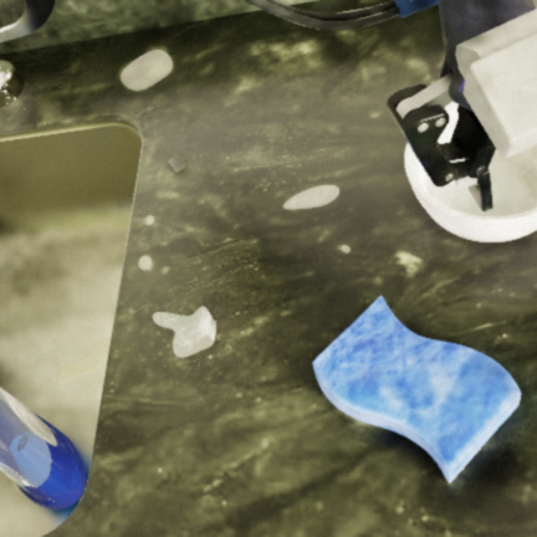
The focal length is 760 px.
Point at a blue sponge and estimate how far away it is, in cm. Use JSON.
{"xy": [368, 358], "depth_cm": 48.5}
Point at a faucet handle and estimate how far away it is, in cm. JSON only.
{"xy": [39, 13], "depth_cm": 70.8}
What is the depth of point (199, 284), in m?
0.575
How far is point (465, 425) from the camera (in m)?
0.446
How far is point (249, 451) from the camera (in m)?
0.488
